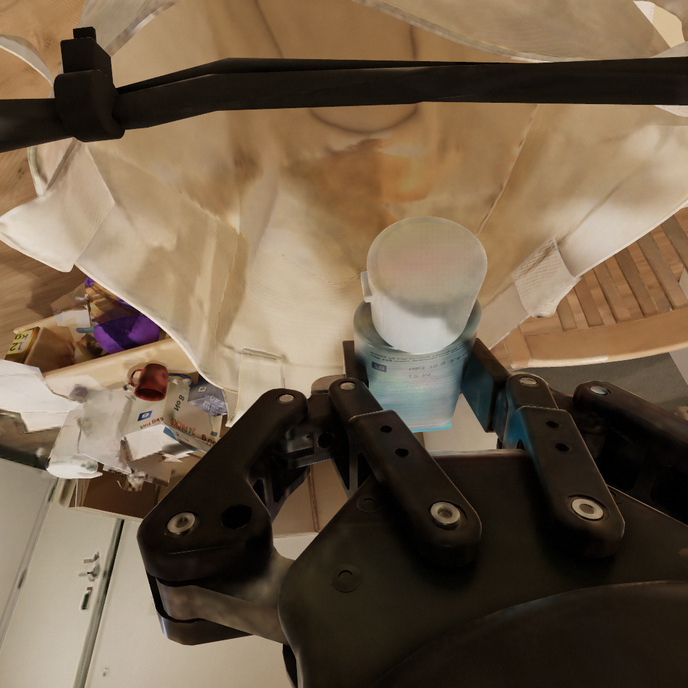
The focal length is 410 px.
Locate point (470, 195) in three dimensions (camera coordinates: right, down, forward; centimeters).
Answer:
(10.2, -11.9, 32.8)

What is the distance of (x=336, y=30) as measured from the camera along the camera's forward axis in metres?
0.392

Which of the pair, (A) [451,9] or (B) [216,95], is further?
(A) [451,9]

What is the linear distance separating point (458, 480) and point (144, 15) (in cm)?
12.9

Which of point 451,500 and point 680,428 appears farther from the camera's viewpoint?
point 680,428

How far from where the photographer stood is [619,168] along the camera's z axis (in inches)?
8.21

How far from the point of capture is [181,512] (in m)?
0.078

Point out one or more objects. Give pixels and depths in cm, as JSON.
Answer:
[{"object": "chair", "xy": [613, 349], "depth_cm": 73.6}]

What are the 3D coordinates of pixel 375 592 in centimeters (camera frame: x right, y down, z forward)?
(0.5, 4.0, 6.5)

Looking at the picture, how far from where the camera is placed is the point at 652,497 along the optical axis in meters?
0.105

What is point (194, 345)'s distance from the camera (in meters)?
0.235

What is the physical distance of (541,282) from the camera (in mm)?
244

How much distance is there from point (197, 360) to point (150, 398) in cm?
144.2

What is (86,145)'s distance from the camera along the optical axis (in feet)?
0.479

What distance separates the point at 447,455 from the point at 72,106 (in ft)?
0.315

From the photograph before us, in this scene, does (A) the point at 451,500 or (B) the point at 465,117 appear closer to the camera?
(A) the point at 451,500

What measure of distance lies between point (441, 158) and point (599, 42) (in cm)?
23.7

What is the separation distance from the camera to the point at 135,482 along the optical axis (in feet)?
5.869
